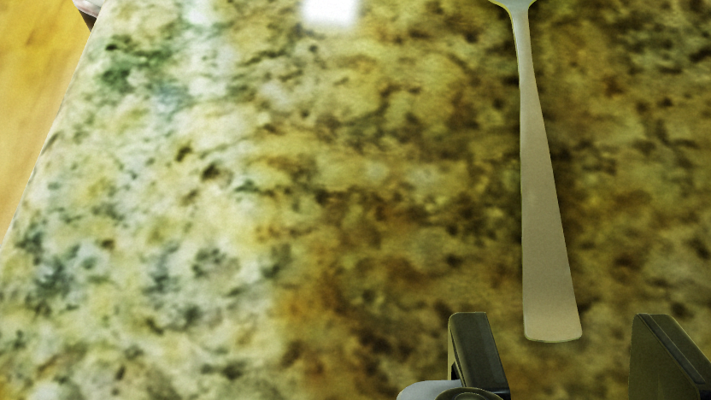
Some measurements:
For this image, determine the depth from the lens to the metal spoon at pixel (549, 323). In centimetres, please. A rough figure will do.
22 centimetres

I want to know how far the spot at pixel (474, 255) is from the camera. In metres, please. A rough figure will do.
0.24 metres

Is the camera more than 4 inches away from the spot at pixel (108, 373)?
yes

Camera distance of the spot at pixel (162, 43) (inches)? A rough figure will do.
11 inches

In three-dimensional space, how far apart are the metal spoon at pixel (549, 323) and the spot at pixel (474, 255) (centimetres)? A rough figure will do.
3 centimetres

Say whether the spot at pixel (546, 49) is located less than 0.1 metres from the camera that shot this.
no

